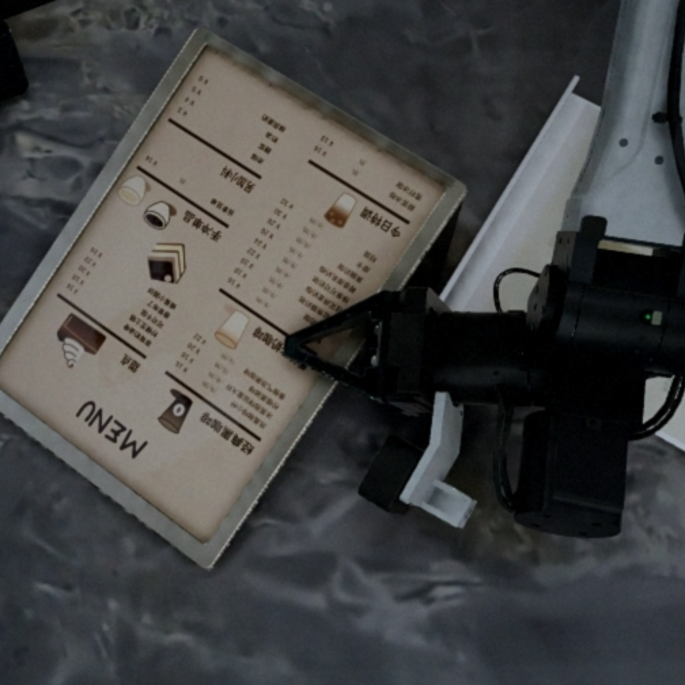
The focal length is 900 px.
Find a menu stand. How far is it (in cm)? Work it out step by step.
Position in the image: (205, 426)
Edge pixels: (92, 485), (342, 110)
Span in pixels = √((342 - 92)² + (485 - 110)²) = 451 px
Physical span ≈ 30.2 cm
Distance = focal length × physical span / span in pixels = 900 × 30.2 / 451 = 60.3 cm
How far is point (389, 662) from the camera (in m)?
0.573
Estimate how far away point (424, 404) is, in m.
0.545
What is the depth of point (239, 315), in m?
0.606
